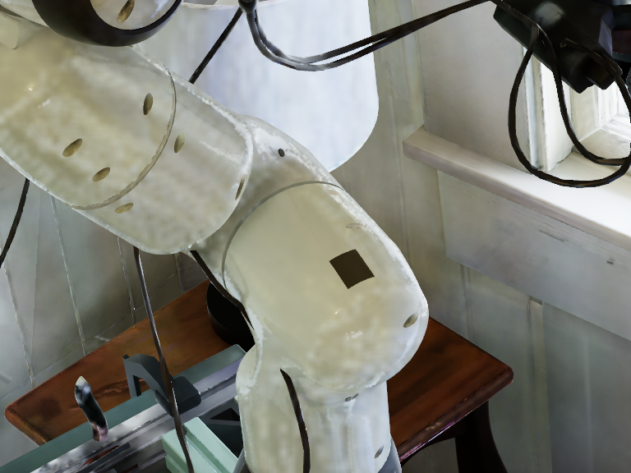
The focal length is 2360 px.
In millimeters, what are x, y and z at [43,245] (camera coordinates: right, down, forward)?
(-297, 9, 2586)

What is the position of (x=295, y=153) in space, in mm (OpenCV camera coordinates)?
(-14, -58, 1644)

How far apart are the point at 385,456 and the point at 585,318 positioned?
0.853 m

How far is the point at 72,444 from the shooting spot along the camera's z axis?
81.01 inches

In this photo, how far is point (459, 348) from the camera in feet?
8.374

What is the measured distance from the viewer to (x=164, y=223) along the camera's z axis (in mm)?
1513

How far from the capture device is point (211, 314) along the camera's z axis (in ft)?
8.518

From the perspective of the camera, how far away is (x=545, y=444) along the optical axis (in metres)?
2.775

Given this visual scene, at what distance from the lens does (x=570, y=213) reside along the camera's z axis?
95.93 inches

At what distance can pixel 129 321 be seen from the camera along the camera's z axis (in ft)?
9.030

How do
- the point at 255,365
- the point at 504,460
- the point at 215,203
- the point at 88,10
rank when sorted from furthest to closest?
the point at 504,460
the point at 255,365
the point at 215,203
the point at 88,10

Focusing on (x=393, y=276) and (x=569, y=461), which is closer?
(x=393, y=276)

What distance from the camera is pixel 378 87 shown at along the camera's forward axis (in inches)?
102.70

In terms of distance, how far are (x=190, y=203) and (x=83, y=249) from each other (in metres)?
1.146

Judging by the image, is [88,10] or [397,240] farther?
[397,240]

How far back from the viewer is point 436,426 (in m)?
2.468

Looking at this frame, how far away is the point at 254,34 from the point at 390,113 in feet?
3.406

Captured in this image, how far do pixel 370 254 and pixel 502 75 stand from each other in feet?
2.934

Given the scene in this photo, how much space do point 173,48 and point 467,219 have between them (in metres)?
0.494

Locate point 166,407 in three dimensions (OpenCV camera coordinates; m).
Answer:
(-0.127, 0.146, 2.012)

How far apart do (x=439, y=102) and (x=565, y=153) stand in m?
0.145

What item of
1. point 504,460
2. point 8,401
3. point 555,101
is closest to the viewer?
point 555,101
